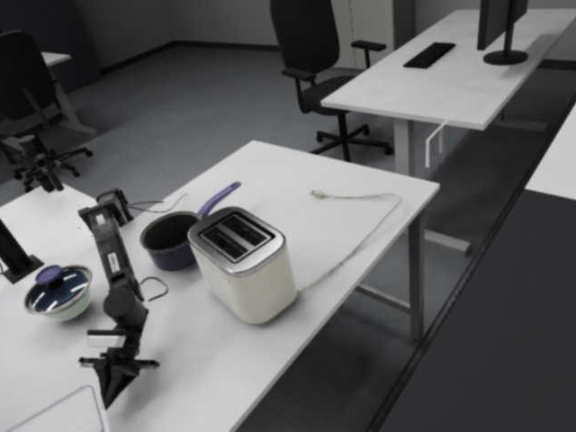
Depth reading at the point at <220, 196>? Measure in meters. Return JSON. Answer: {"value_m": 1.27}
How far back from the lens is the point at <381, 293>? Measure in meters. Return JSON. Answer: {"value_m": 1.71}
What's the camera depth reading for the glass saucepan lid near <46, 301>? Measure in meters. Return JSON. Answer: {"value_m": 1.04}
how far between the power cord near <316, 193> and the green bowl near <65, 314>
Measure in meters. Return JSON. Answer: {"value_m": 0.76}
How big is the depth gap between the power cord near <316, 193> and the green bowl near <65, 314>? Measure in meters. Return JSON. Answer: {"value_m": 0.27}
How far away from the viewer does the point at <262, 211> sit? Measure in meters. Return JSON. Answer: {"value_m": 1.33}
